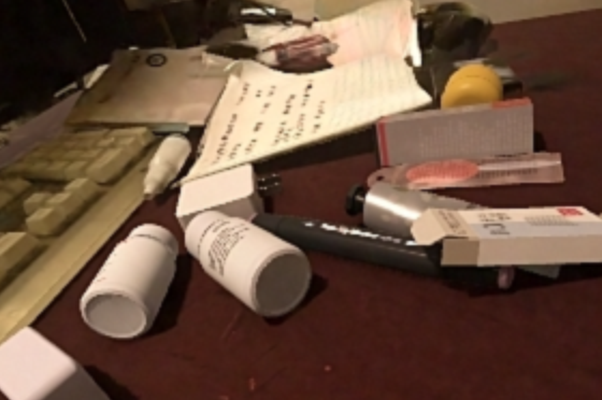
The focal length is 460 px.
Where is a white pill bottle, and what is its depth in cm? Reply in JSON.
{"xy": [123, 276], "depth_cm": 22.1}
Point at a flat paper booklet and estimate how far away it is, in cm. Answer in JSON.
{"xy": [140, 84], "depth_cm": 47.7}
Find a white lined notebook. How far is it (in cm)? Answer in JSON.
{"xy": [265, 106], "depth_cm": 42.5}
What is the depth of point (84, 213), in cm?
32.8
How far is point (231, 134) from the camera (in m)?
0.414
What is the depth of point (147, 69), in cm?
50.0
